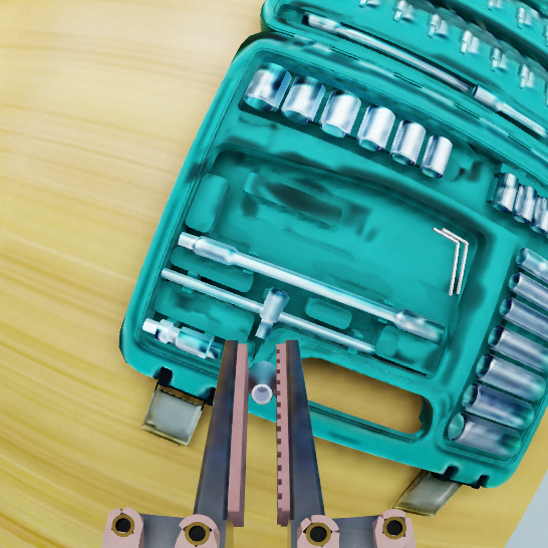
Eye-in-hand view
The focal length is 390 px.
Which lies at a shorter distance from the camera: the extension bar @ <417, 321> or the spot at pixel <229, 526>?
spot at pixel <229, 526>
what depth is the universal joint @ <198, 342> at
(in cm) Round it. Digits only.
19
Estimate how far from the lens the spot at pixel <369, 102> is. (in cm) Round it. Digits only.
20
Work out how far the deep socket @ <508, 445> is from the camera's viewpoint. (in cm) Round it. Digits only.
18
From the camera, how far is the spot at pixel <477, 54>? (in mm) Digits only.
195
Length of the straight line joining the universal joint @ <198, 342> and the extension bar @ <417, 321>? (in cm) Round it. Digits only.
11
